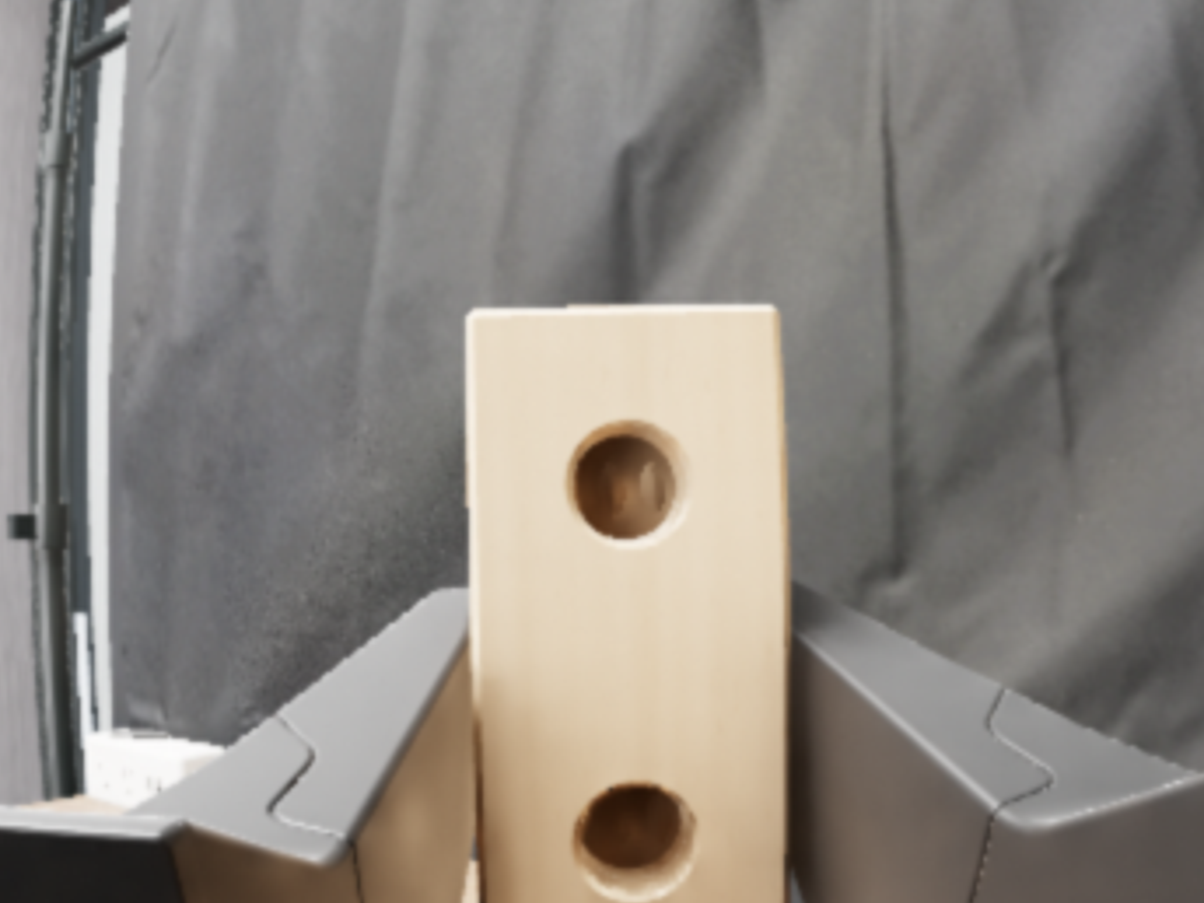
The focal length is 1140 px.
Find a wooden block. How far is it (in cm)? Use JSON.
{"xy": [610, 495], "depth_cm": 10.0}
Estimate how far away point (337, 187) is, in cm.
87.7
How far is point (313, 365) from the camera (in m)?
0.879
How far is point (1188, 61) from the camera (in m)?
0.499
